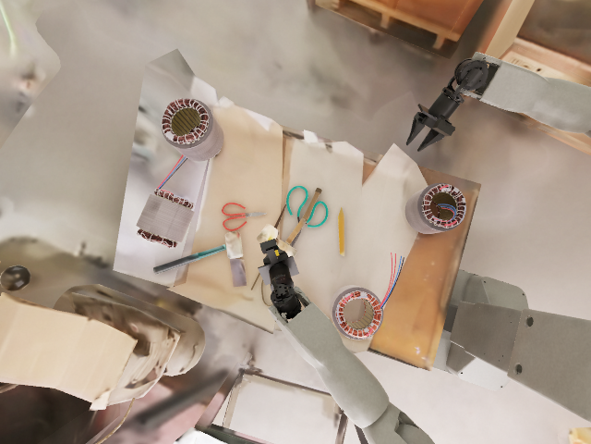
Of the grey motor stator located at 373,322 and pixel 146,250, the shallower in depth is the grey motor stator located at 373,322.
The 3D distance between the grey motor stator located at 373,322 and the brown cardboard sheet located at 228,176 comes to twenty-six inches.
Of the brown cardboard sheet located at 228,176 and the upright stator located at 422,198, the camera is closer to the upright stator.
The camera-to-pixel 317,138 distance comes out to forty-five inches.
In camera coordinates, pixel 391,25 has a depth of seventy-six inches.
